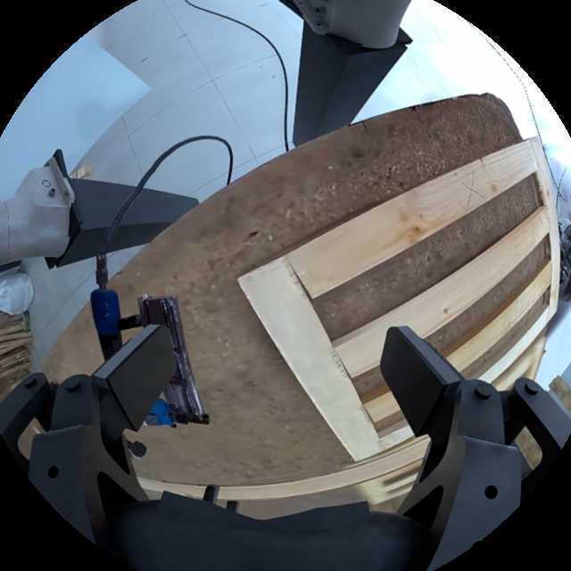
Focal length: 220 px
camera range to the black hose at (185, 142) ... 17.5 inches
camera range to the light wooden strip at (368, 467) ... 8.5 inches
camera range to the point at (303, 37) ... 9.6 inches
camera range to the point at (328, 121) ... 19.9 inches
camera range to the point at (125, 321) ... 11.8 inches
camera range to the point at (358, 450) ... 15.9 inches
